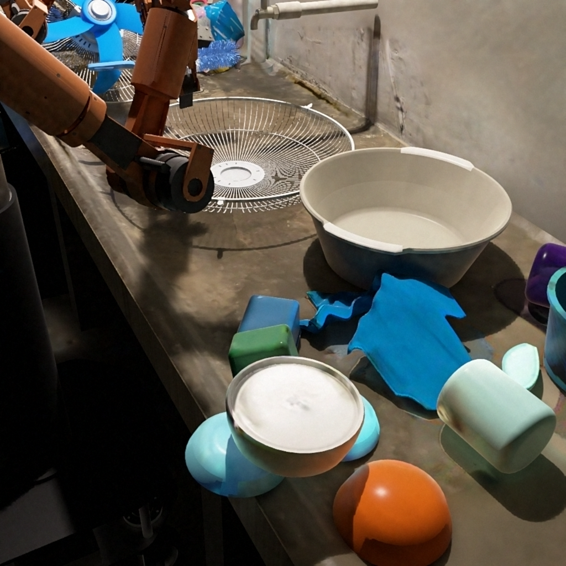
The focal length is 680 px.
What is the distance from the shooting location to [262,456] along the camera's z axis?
2.113 feet

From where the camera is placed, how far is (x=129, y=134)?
73.5 cm

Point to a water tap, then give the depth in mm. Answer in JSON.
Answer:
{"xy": [294, 7], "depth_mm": 1259}

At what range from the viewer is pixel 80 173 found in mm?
1240

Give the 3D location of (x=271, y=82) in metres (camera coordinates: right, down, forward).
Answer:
(-0.028, -0.493, 1.681)

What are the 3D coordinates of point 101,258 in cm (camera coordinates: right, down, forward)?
(-29.2, -4.0, 109.8)

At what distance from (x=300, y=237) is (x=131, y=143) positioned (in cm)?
42.3

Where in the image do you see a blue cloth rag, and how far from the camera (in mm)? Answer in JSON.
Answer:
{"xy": [408, 326], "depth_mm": 849}

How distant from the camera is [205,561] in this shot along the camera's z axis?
1.653m

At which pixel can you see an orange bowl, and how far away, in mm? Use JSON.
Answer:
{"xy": [418, 515], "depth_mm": 645}

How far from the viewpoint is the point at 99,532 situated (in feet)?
4.643

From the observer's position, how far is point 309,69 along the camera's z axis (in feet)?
5.368

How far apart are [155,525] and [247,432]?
35.32 inches

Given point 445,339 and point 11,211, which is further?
point 11,211

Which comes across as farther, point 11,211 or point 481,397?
point 11,211

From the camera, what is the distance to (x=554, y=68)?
1.018m

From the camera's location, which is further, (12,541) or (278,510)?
(12,541)

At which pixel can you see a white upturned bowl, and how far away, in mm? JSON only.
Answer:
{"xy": [271, 412], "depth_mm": 677}

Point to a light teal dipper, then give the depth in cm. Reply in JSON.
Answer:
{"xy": [470, 401], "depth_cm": 72.6}

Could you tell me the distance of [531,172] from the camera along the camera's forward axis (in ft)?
3.647

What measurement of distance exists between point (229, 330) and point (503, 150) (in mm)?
578

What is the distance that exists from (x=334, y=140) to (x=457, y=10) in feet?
1.185
